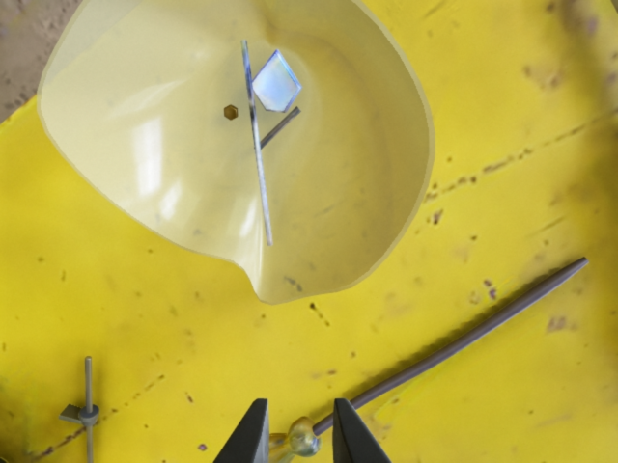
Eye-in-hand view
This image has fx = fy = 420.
### How far is the spot at (287, 68) located from the yellow handled screwdriver @ (533, 293) in cm? A rough figure will do.
Just about 13 cm.

### In three-dimensional space, how far apart are the spot at (337, 430) and the short pin @ (289, 118) in cm? A rough figure will do.
The distance is about 11 cm.

### What's the z-distance of the spot at (91, 411) from the camera in cm? A rough figure will do.
21 cm from the camera.

